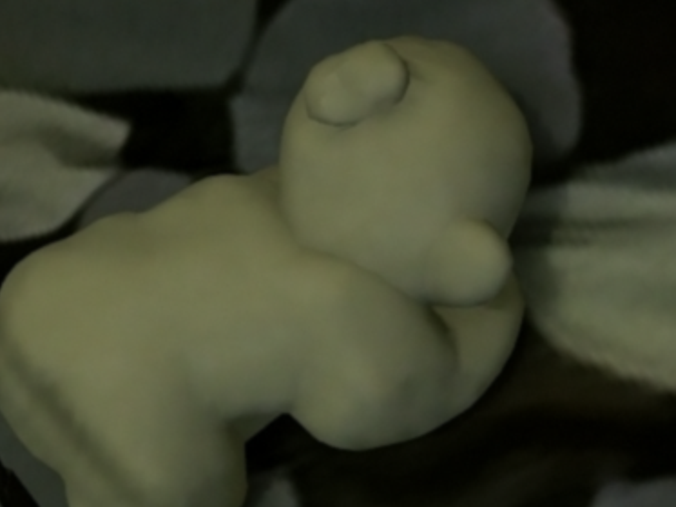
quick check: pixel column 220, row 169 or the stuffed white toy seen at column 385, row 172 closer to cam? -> the stuffed white toy seen at column 385, row 172
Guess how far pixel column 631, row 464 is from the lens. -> 54.2 cm
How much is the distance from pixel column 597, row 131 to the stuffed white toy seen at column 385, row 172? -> 9.2 cm
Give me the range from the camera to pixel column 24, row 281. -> 49.0 cm
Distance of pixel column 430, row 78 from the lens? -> 48.8 cm
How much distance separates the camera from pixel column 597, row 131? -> 54.6 cm
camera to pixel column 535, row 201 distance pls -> 55.3 cm
